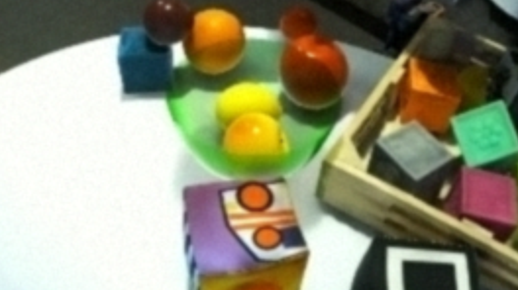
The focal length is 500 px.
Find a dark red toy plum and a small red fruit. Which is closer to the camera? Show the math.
Dark red toy plum: at (165, 24), depth ~ 47.2 cm
Small red fruit: at (303, 18), depth ~ 57.0 cm
Depths: 47.2 < 57.0
Answer: dark red toy plum
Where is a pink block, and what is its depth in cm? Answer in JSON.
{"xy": [467, 193], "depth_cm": 40.3}
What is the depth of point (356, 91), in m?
0.56
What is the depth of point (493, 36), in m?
0.70
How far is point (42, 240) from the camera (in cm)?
41.5
